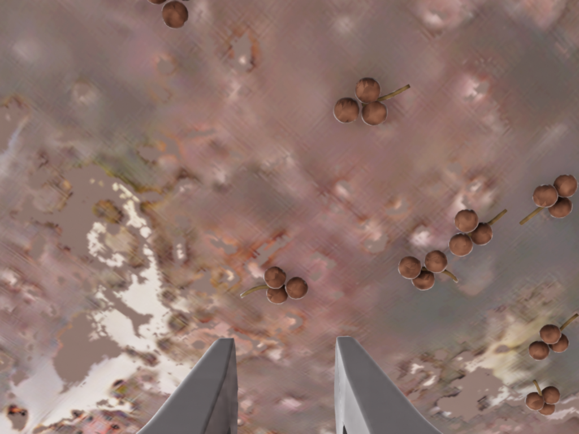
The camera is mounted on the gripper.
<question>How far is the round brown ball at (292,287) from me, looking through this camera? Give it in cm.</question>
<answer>approx. 13.3cm</answer>
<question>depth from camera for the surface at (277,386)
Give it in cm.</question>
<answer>approx. 15.9cm</answer>
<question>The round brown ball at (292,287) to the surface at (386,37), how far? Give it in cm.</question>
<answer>approx. 5.2cm</answer>
